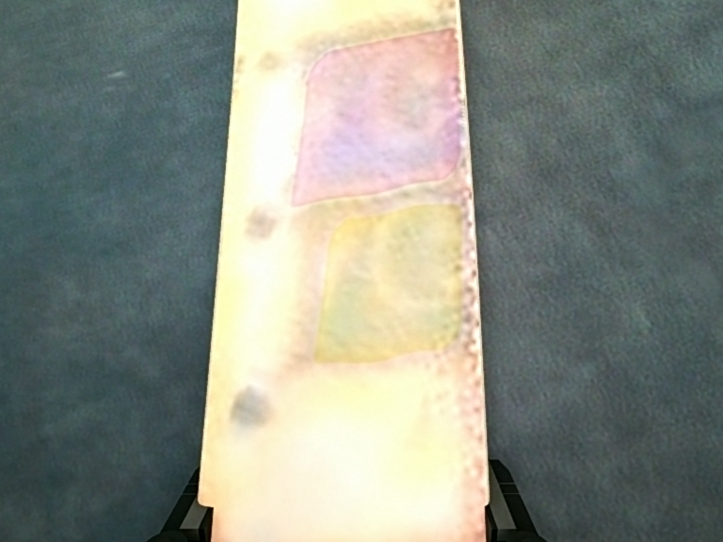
The spot at pixel (386, 541) sits 11.5 centimeters from the camera.
The spot at pixel (0, 342) sits 16.9 centimeters from the camera.
The spot at pixel (76, 389) sits 16.5 centimeters from the camera.
The spot at pixel (567, 62) sits 18.8 centimeters from the camera.
The spot at pixel (392, 358) sits 12.4 centimeters from the camera.
The spot at pixel (600, 388) sits 16.0 centimeters from the camera.
The camera is separated from the spot at pixel (117, 44) by 19.5 centimeters.
